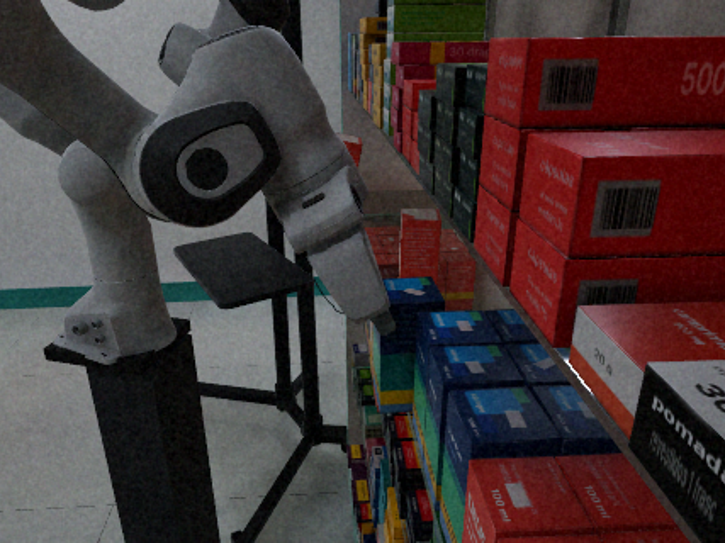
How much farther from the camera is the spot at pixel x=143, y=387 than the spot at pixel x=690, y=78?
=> 764 mm
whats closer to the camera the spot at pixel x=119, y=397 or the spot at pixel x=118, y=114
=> the spot at pixel x=118, y=114
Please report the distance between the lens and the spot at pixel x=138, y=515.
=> 1167 mm
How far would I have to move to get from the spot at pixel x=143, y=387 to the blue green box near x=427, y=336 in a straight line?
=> 708 mm
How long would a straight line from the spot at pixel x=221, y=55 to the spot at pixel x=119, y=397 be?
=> 801 mm
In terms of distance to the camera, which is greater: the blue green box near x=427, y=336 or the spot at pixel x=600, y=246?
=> the blue green box near x=427, y=336
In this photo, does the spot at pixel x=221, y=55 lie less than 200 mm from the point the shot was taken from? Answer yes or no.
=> no
